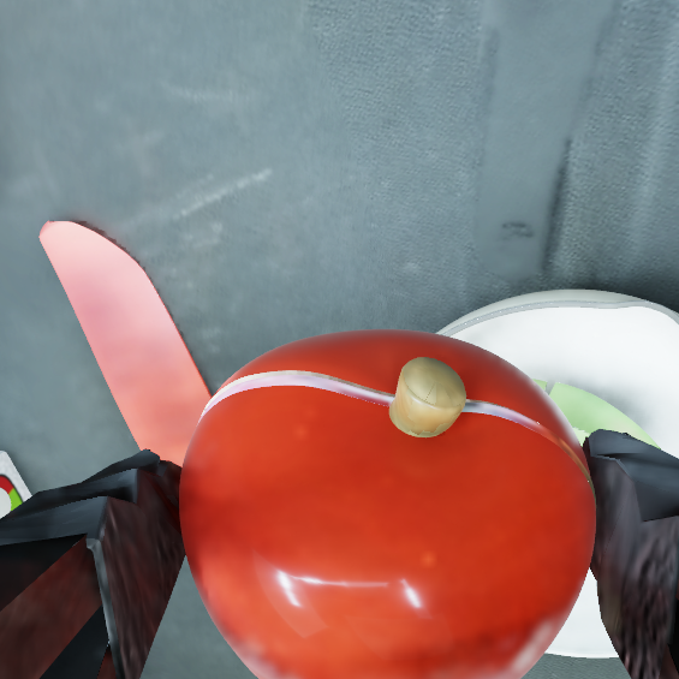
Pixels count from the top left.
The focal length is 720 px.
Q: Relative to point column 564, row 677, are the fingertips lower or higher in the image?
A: Higher
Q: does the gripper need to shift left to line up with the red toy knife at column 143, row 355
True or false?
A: True
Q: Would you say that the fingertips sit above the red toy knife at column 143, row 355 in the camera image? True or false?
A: False
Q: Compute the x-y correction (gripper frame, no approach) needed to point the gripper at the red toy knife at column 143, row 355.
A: Left: 8.6 centimeters, then down: 4.1 centimeters
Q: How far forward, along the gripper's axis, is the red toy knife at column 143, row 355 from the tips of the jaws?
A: Approximately 16.4 centimeters
